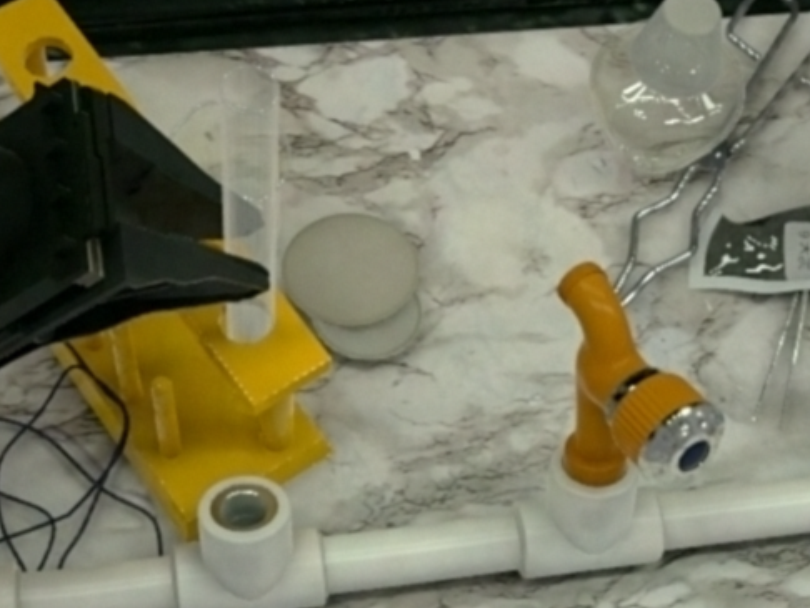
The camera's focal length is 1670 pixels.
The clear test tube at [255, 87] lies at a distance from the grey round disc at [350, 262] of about 9.7 in.
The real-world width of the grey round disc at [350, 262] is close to 2.6 in.
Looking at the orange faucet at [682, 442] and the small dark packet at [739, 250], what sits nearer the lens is the orange faucet.
